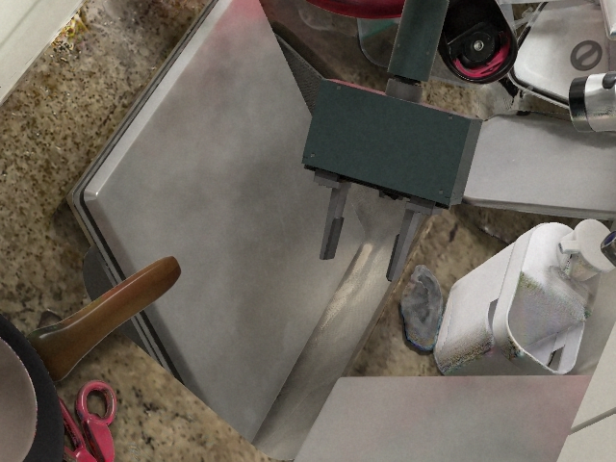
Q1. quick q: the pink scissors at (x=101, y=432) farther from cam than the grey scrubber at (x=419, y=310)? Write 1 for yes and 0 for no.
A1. 0

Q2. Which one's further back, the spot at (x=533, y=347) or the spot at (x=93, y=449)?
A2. the spot at (x=533, y=347)

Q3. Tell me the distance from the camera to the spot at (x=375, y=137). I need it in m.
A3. 1.89 m

